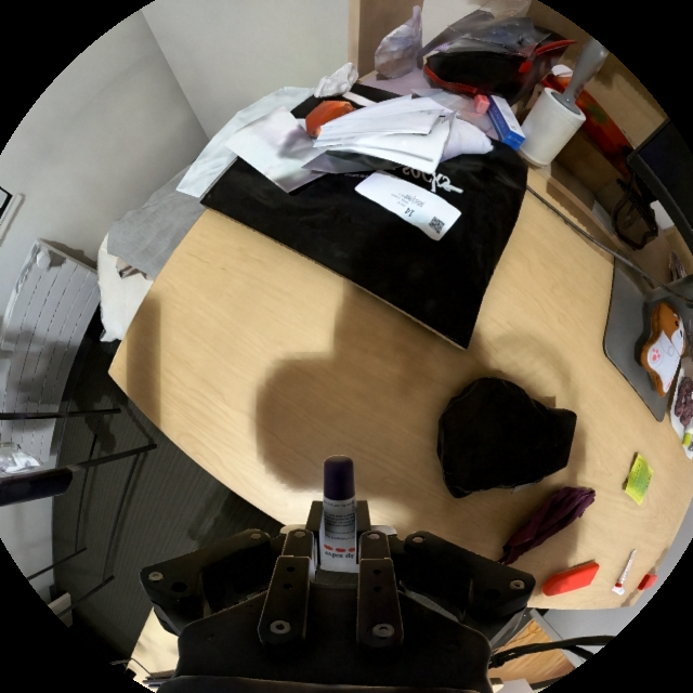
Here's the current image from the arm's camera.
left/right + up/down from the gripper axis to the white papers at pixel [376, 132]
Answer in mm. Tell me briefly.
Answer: The gripper should go 30mm to the right and 289mm up.
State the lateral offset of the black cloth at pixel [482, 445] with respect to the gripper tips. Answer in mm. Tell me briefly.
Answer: Approximately 117mm to the right.
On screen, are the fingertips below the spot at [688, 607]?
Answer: No.
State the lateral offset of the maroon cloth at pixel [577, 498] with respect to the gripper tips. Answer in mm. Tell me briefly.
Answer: Approximately 284mm to the right.
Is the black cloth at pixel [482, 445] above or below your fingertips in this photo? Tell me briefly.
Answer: The black cloth at pixel [482, 445] appears above the fingertips in the photo.
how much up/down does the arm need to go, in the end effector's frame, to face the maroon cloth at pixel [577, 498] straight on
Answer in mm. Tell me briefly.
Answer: That's 77mm down, gripper frame.
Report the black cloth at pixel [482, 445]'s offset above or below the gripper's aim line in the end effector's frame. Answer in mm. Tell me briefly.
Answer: Estimate: 23mm up.
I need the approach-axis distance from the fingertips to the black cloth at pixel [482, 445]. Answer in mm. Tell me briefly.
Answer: The black cloth at pixel [482, 445]: 57mm.
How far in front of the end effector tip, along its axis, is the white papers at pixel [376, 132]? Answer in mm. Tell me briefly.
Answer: Something like 12mm.
